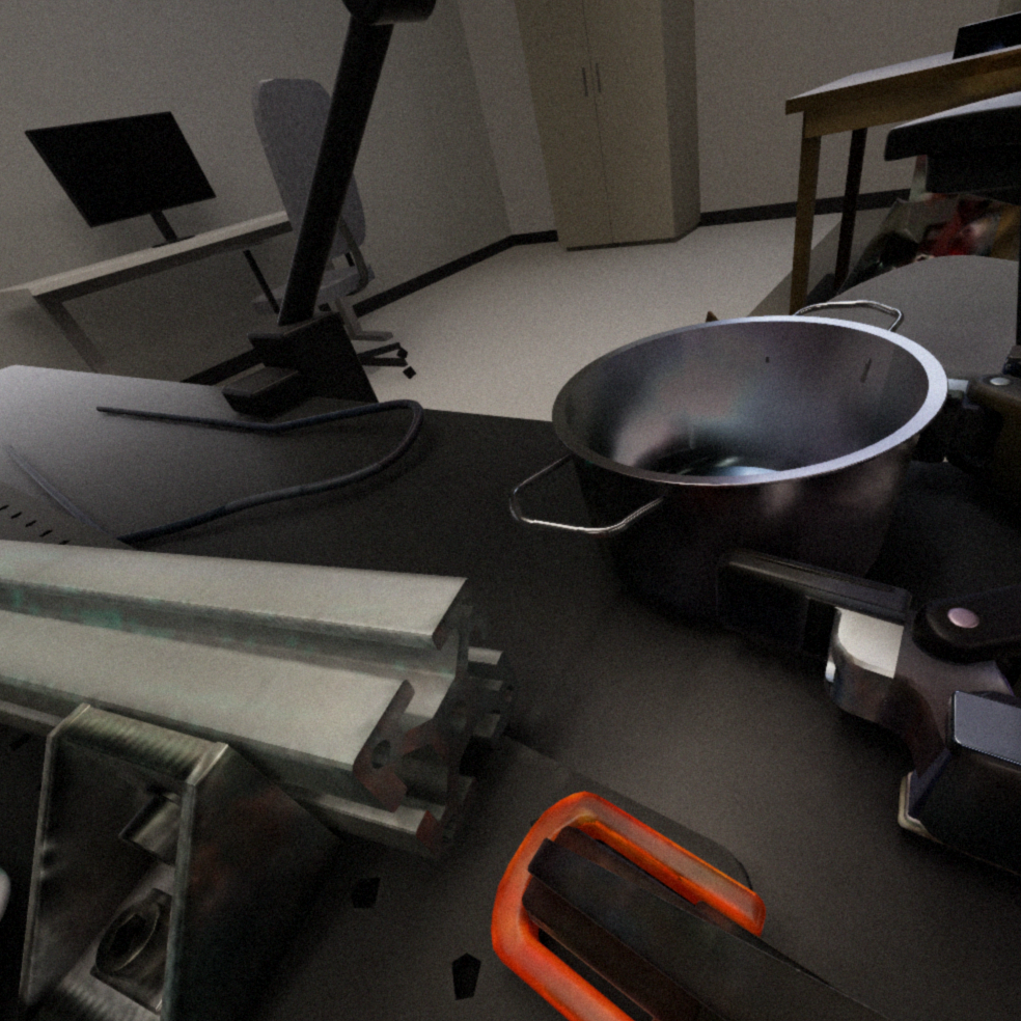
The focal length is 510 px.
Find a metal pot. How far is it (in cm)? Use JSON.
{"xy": [675, 423], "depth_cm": 18.7}
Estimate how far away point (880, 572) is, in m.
0.145
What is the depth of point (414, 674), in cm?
10.0
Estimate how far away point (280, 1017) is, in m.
0.085
